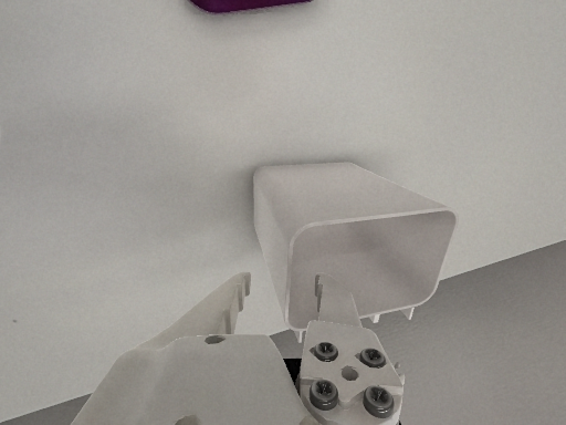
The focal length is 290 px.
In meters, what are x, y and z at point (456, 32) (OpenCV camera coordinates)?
(0.127, -0.132, 0.214)

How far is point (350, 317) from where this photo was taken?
0.099 metres

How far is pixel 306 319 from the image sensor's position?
0.517 ft

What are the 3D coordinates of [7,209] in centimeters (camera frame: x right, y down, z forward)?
(-17.0, -0.2, 18.0)

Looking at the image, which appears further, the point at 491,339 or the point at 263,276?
the point at 491,339

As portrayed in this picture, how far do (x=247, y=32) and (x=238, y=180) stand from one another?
9.4cm

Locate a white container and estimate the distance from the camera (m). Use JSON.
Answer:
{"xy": [321, 228], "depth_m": 0.242}

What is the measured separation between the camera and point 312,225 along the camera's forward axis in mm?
126

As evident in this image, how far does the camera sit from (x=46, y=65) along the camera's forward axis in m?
0.157

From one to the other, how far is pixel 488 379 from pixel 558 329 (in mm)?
121

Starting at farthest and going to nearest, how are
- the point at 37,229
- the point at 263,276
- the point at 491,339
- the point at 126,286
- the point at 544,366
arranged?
the point at 491,339 → the point at 544,366 → the point at 263,276 → the point at 126,286 → the point at 37,229

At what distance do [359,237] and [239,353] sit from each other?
0.599ft

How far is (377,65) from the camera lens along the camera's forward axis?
0.208 m

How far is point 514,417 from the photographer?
26.4 centimetres

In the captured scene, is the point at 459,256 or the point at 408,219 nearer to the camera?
the point at 408,219

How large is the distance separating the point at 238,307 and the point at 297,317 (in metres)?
0.047

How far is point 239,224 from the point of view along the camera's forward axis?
230 mm

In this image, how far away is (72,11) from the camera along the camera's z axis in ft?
0.494
